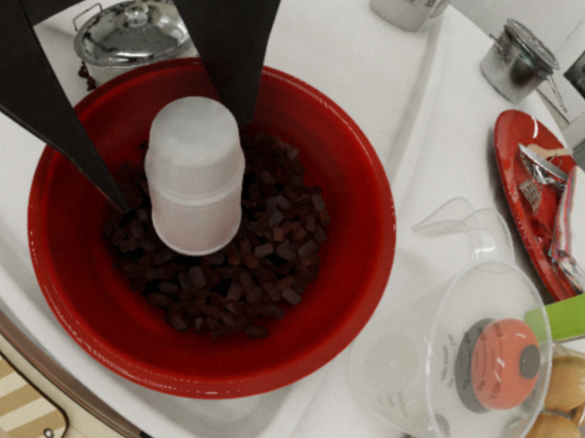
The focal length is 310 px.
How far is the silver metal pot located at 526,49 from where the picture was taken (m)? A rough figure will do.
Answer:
0.27 m
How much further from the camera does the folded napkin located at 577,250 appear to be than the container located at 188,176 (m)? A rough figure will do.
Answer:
0.13 m
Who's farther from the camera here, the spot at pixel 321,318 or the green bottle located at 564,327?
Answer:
The green bottle located at 564,327
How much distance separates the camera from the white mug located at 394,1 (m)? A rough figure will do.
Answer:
0.30 m
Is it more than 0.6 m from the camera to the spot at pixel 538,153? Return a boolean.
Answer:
False
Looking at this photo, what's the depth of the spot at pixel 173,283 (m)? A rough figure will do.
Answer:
0.14 m
